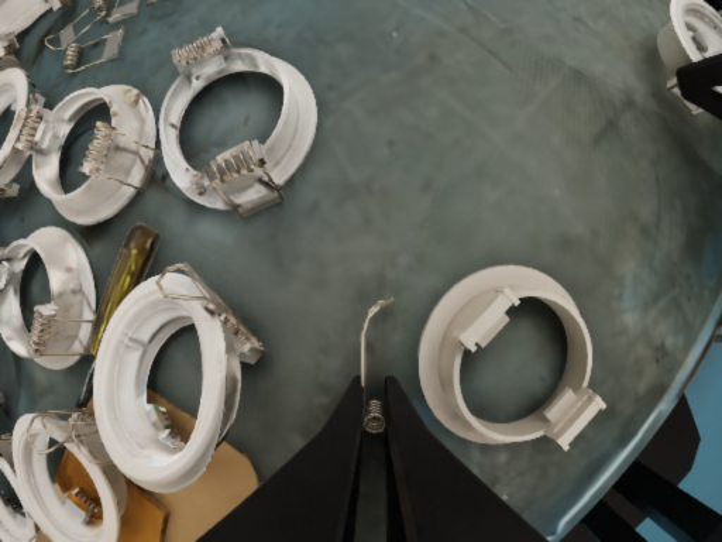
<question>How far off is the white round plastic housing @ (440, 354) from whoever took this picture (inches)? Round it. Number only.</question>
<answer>4</answer>
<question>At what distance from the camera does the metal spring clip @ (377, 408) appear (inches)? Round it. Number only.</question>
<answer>4</answer>
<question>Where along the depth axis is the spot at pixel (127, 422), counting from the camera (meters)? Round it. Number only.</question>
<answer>0.09</answer>
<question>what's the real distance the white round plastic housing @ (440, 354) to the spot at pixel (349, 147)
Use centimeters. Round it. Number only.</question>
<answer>7</answer>
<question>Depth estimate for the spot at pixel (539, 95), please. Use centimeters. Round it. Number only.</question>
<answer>12</answer>
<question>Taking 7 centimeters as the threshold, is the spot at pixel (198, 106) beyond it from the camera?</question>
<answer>Yes.</answer>
